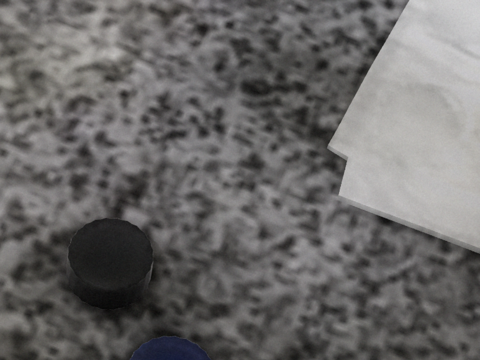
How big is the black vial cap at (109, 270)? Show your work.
Physical size: about 2.7 cm
Endpoints: (109, 218), (109, 309)
Size in pixels = 309 - 218 = 91 px
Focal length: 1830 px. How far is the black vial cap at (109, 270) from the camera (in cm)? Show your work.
Distance = focal length * physical size / size in pixels = 1830 * 2.7 / 91 = 54.3 cm
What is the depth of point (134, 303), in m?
0.542
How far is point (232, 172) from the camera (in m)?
0.567
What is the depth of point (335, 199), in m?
0.566
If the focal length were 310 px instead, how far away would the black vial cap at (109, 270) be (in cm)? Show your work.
Distance = focal length * physical size / size in pixels = 310 * 2.7 / 91 = 9.2 cm
